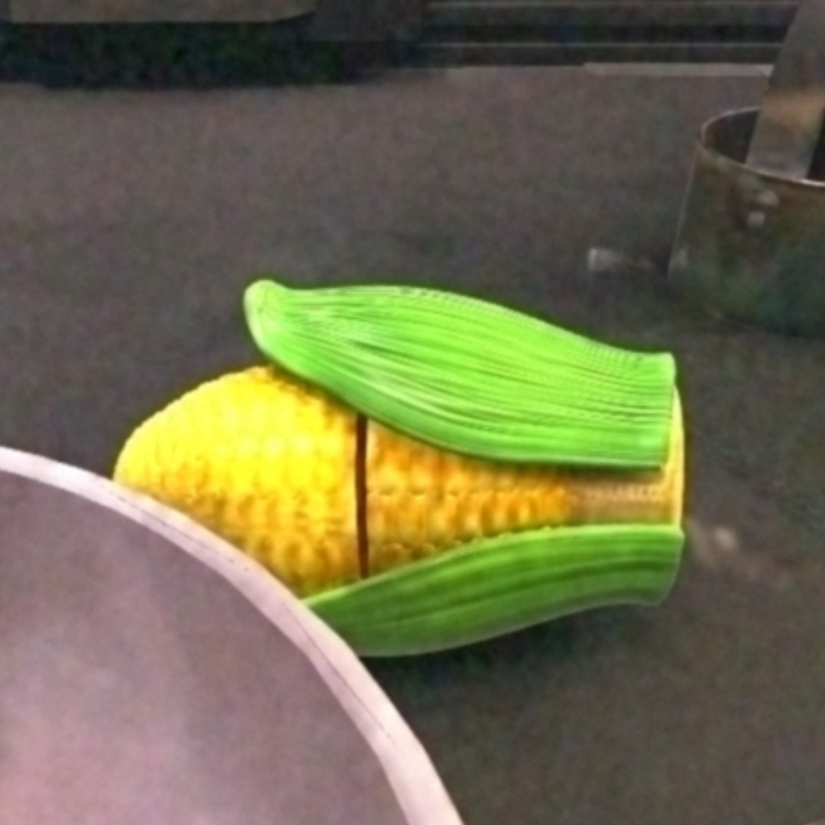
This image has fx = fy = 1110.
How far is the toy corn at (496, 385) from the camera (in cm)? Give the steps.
Real size ≈ 5.5 cm
Endpoints: (245, 314), (669, 434)
Apparent size = √((669 − 245)² + (434 − 314)²) = 441 px
Distance = focal length × real size / apparent size = 1110 × 5.5 / 441 = 13.8 cm
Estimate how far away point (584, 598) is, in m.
0.142
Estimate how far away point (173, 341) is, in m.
0.237
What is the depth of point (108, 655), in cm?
10.5
